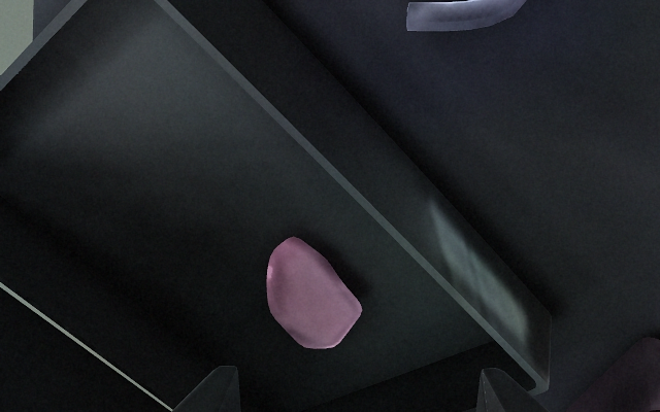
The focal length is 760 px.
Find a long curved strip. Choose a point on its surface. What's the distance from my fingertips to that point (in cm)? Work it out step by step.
Where the fingertips would meet: at (358, 399), depth ~ 11.5 cm
Long curved strip: at (452, 10), depth ~ 12.2 cm
Forward = object depth - fingertip depth = 12.2 - 11.5 = 0.7 cm
Right of the fingertips ~ 1.5 cm
Down from the fingertips ~ -6.1 cm
Straight-line distance = sqrt(forward**2 + right**2 + down**2) = sqrt(0.7**2 + 1.5**2 + (-6.1)**2) = 6.3 cm
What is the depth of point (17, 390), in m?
0.190
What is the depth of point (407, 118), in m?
0.167
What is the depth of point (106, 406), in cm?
20.8
